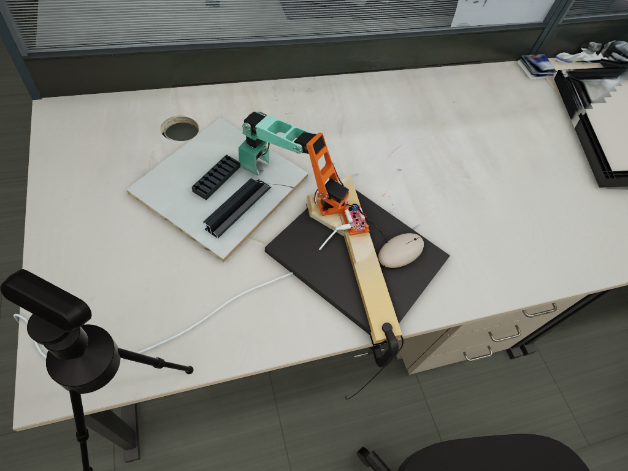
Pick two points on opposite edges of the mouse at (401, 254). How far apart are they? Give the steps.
True size ~ 6.5 cm
Edges: (393, 237), (407, 265)
Size in the image = sqrt((407 - 393)**2 + (265 - 237)**2) = 31 px
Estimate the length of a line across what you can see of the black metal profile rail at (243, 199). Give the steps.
True size ~ 16.7 cm
Edges: (207, 232), (263, 181)
Size in the image = sqrt((263 - 207)**2 + (232 - 181)**2) = 76 px
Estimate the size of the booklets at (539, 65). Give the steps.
True size ~ 8.8 cm
Edges: (522, 67), (552, 65)
Size in the image = sqrt((552 - 522)**2 + (67 - 65)**2) = 30 px
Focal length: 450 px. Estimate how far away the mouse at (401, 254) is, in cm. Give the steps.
Depth = focal length * true size / size in the image = 450 * 6.5 / 31 = 94.4 cm
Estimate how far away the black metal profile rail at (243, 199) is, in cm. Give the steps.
Depth = focal length * true size / size in the image = 450 * 16.7 / 76 = 98.9 cm
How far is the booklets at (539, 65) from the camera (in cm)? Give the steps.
Depth = focal length * true size / size in the image = 450 * 8.8 / 30 = 132.0 cm
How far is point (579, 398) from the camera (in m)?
1.618
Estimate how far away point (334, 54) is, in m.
1.191
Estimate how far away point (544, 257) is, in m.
1.000
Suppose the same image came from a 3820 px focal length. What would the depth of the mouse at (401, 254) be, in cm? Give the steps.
Depth = focal length * true size / size in the image = 3820 * 6.5 / 31 = 801.0 cm
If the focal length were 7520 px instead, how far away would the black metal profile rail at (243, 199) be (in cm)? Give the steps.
Depth = focal length * true size / size in the image = 7520 * 16.7 / 76 = 1652.4 cm
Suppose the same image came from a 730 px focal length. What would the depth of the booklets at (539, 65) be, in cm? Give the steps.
Depth = focal length * true size / size in the image = 730 * 8.8 / 30 = 214.1 cm
